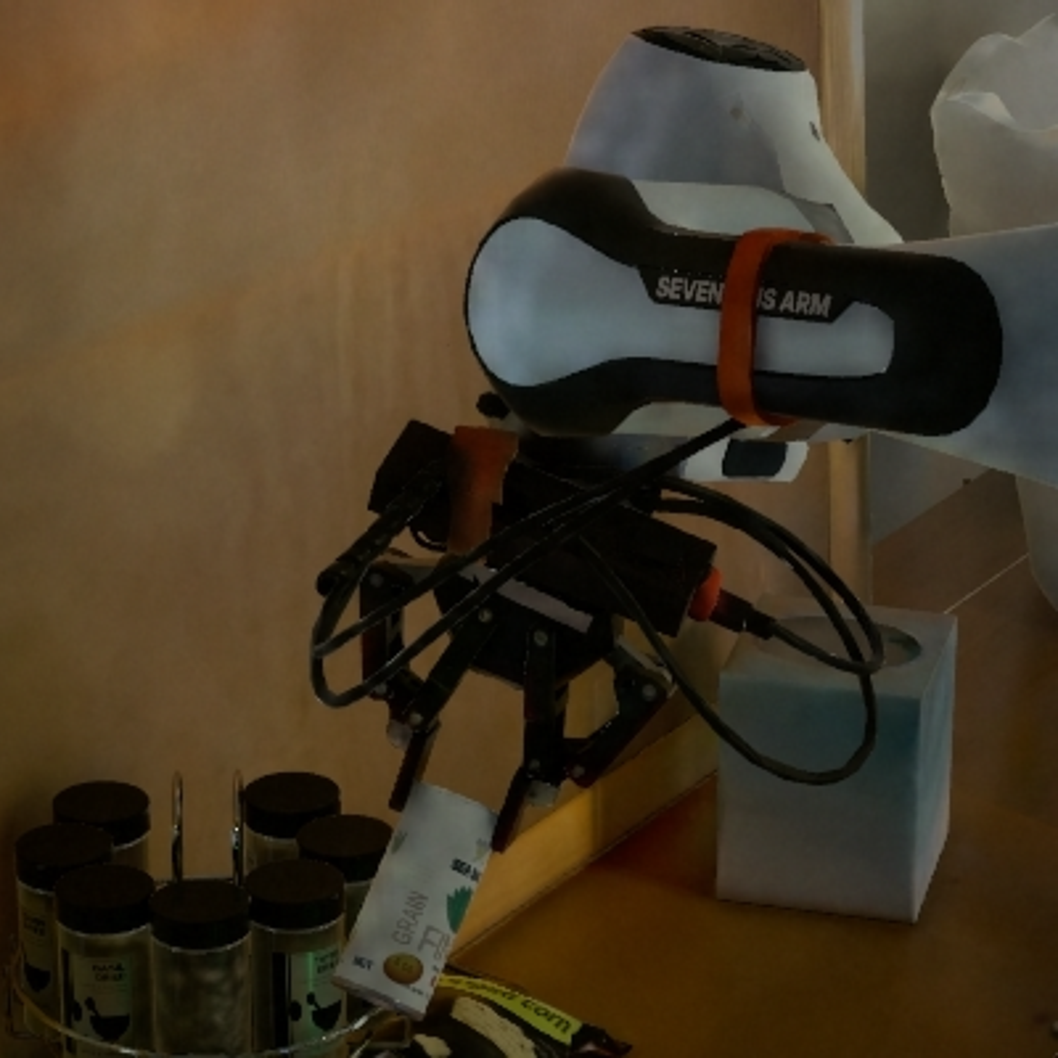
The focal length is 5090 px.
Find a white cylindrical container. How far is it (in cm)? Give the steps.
Position in the image: (453, 853)
Opposite edges: (374, 1004), (460, 796)
Apparent span = sqrt((460 - 374)^2 + (1004 - 796)^2) = 225 px
True span: about 9.3 cm
Distance = focal length * true span / apparent span = 5090 * 9.3 / 225 = 210.4 cm
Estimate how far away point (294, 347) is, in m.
2.440
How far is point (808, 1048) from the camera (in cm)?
256.4
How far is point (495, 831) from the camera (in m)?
2.105
